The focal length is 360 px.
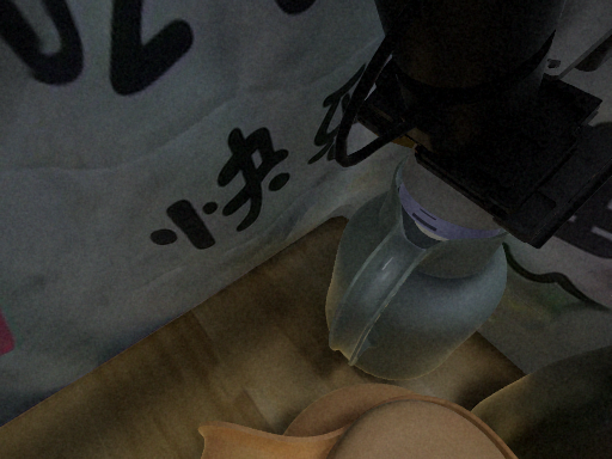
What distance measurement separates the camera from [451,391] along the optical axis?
405 mm

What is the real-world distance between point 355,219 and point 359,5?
16.8 cm

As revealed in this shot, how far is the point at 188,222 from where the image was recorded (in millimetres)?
287

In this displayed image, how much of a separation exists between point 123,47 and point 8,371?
13.01 inches

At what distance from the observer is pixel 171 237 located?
11.83 inches

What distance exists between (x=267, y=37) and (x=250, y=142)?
9.4 cm

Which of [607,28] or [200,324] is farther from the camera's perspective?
[200,324]

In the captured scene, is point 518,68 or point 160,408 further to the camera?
point 160,408

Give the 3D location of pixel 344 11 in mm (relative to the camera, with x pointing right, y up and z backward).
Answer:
(26, 148, -243)

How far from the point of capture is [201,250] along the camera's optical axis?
34.3 centimetres

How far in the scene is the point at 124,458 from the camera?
1.148 ft

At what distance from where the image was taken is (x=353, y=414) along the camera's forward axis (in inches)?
8.40

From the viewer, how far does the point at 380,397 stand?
0.225 meters

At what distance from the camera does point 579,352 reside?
0.321 metres

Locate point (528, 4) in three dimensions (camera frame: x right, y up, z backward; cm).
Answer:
(5.8, 5.8, -9.3)

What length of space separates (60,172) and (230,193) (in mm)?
117

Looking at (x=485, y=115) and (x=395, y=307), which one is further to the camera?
(x=395, y=307)
